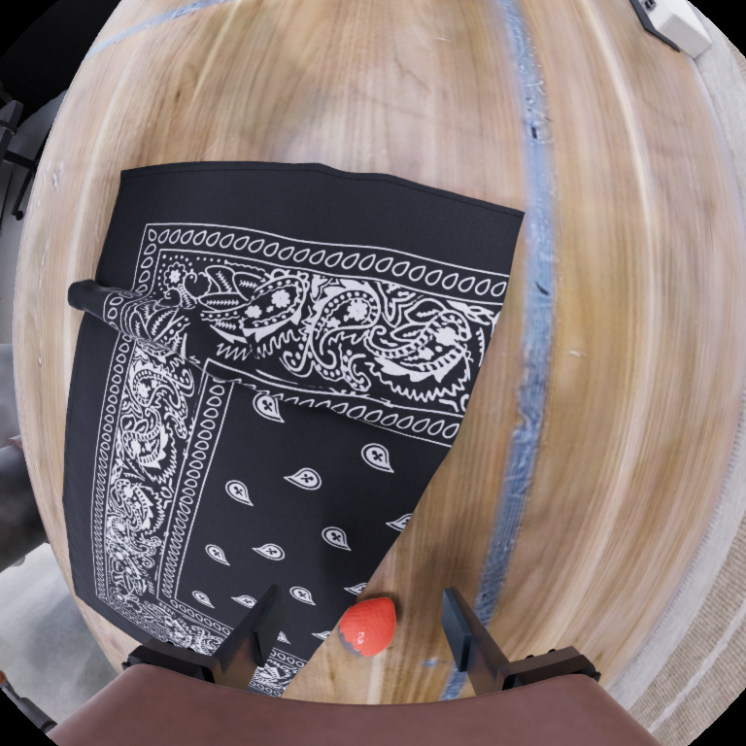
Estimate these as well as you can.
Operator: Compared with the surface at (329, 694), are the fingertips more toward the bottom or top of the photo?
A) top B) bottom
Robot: A) top
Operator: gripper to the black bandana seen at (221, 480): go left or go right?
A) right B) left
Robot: B) left
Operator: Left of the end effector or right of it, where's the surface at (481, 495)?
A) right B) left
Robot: A) right
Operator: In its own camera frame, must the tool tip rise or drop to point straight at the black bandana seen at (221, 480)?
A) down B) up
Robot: B) up
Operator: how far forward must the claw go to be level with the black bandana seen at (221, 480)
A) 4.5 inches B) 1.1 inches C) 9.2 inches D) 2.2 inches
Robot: D) 2.2 inches
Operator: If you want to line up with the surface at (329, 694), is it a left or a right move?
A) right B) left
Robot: B) left
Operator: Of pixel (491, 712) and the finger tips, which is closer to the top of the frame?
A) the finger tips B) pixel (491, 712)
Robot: A) the finger tips
